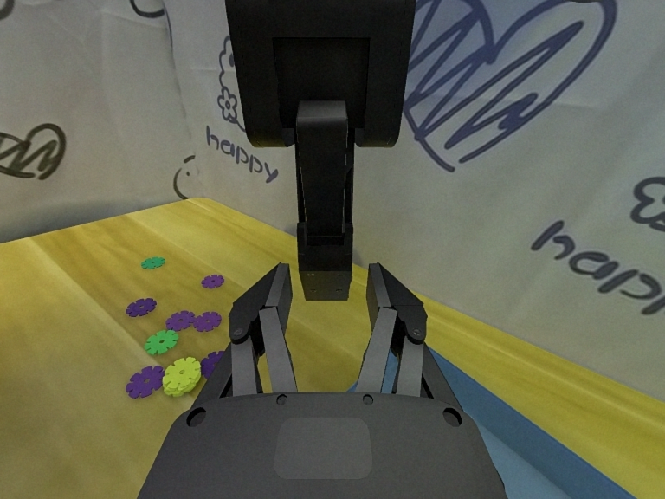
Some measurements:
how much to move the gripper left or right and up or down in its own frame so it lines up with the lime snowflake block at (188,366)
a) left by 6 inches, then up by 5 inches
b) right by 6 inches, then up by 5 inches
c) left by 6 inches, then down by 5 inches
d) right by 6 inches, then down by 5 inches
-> c) left by 6 inches, then down by 5 inches
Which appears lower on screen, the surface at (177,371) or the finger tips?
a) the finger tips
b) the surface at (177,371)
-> b) the surface at (177,371)
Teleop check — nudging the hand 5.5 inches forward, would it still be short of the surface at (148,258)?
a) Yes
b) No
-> a) Yes
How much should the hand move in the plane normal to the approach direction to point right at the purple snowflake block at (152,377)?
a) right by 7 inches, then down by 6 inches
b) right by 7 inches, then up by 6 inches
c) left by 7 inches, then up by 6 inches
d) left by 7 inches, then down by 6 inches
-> d) left by 7 inches, then down by 6 inches
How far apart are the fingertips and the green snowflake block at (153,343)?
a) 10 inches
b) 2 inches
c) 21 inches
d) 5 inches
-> a) 10 inches
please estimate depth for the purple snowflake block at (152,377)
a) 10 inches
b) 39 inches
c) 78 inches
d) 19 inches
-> a) 10 inches
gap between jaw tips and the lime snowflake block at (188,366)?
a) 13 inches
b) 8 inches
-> b) 8 inches
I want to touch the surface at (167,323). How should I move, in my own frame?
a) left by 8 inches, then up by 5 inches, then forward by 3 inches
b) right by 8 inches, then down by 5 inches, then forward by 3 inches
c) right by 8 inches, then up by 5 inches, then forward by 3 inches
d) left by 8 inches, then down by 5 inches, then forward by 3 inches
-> d) left by 8 inches, then down by 5 inches, then forward by 3 inches
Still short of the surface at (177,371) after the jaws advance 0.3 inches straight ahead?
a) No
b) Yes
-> b) Yes
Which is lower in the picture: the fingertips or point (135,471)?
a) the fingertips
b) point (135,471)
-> b) point (135,471)
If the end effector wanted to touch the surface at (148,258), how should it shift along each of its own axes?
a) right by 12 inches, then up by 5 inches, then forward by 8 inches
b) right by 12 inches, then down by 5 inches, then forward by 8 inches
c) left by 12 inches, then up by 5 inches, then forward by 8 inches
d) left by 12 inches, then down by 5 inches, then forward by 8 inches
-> d) left by 12 inches, then down by 5 inches, then forward by 8 inches
